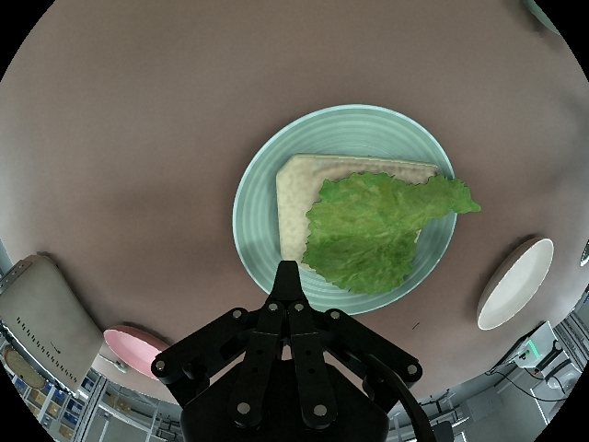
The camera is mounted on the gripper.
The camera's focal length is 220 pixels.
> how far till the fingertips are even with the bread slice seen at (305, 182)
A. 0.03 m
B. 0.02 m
A.
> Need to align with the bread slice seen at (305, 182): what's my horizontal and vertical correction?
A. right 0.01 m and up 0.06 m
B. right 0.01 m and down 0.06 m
A.
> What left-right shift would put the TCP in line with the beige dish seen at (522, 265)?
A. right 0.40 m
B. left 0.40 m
A.
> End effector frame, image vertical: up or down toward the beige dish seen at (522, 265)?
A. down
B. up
A.
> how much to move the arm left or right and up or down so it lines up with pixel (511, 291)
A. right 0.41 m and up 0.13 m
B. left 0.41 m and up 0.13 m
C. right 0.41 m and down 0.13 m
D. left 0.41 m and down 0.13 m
C.
